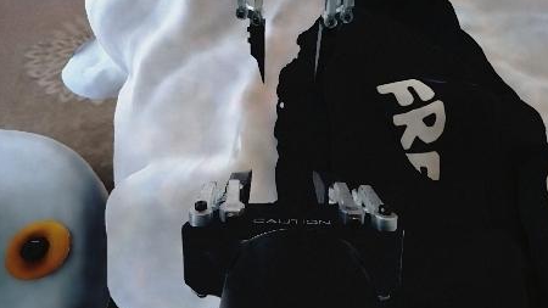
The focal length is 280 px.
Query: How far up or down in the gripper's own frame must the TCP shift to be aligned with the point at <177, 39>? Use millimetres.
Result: 127 mm up
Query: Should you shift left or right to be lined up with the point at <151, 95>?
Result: Left
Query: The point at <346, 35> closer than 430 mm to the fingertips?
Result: Yes
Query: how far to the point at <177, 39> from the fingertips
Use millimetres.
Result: Around 208 mm
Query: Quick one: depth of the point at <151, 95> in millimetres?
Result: Around 333 mm
